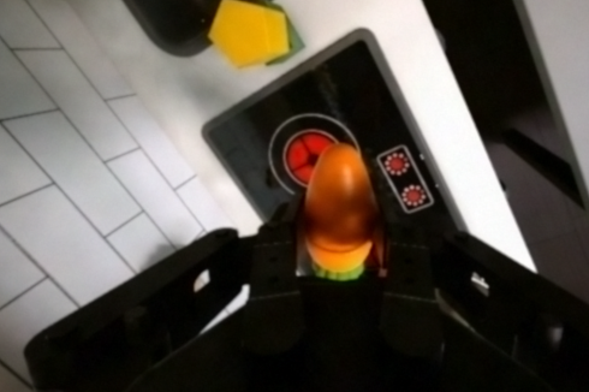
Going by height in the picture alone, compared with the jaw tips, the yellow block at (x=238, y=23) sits higher.
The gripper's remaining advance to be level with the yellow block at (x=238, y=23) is 4.1 centimeters.
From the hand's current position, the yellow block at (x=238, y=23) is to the left.
